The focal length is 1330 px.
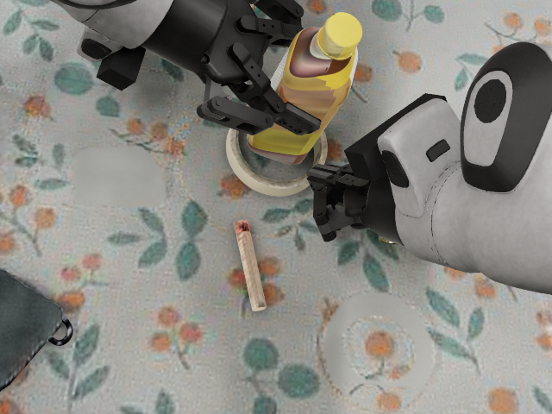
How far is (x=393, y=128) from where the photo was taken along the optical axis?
1.018 metres

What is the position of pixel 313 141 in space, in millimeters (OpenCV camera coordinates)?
(33, -57, 1161)

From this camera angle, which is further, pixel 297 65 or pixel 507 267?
pixel 297 65

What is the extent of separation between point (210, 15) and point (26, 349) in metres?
0.317

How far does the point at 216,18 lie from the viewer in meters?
1.046

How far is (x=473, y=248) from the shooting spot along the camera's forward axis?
3.199ft

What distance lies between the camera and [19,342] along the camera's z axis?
3.621 feet

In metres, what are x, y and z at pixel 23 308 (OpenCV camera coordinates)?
(-0.212, 0.085, 1.117)

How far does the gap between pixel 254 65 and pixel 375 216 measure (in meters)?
0.157

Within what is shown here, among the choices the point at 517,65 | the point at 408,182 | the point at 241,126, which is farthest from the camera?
the point at 241,126

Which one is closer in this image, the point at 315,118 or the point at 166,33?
the point at 166,33

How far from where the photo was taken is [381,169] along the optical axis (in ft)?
3.397

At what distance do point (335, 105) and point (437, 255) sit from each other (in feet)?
0.516

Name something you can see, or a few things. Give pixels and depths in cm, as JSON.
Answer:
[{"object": "light wooden stick", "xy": [256, 306], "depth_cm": 116.8}]

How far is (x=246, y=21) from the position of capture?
3.555ft

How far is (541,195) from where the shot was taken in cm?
92.7

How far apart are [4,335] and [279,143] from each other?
0.945 ft

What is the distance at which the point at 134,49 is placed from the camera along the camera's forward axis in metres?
1.103
